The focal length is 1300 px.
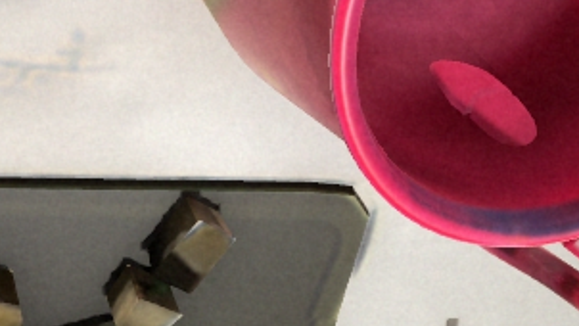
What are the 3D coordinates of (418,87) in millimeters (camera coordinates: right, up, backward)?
(30, 17, -305)

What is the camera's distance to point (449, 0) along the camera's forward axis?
0.326m

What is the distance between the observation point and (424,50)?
31.6 cm

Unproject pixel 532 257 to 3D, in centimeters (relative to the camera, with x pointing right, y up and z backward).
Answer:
(5.2, -2.1, -28.8)

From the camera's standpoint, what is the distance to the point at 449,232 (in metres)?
0.239

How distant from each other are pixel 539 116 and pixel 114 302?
0.130 meters

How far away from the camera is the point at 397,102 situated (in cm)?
30.0

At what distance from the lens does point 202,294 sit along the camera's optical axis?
0.366m

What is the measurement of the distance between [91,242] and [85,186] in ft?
0.058

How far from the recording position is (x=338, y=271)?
0.376 metres

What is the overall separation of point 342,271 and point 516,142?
11.1 centimetres

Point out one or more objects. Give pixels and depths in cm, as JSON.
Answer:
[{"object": "block", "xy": [211, 238], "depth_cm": 34.1}]

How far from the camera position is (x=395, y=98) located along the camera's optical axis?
30.1cm

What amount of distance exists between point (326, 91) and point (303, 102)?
0.021 meters

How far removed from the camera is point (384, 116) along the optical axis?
0.294 metres
